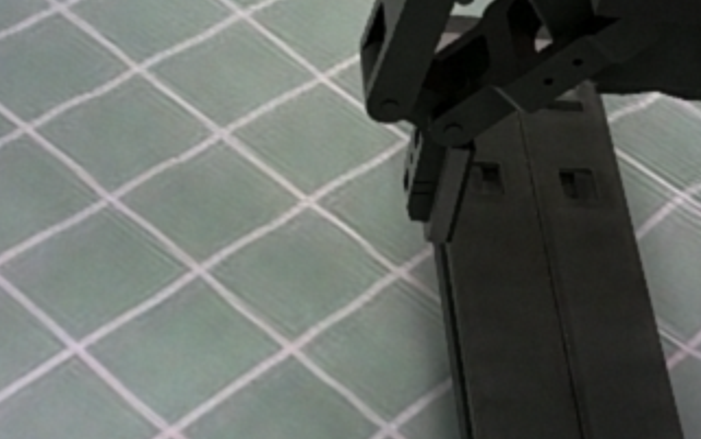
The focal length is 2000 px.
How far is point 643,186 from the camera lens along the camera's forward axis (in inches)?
25.40

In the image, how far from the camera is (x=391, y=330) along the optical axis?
1.934 feet

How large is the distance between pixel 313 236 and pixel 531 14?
0.125 metres

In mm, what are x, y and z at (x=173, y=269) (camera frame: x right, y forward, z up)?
(-52, 593, -15)

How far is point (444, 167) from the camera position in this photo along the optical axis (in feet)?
1.727

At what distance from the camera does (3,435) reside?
1.774 ft

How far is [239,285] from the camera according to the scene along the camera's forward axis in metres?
0.593

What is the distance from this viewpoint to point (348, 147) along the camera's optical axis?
2.112 ft

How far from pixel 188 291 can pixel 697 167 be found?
7.13 inches

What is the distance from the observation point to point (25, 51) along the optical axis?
651 millimetres

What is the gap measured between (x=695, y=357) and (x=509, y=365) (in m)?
0.068

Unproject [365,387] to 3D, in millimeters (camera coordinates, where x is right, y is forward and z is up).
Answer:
(4, 573, -48)

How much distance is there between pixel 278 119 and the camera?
2.125 feet

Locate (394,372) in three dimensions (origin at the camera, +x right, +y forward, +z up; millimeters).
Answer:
(13, 578, -44)

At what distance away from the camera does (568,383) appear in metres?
0.564
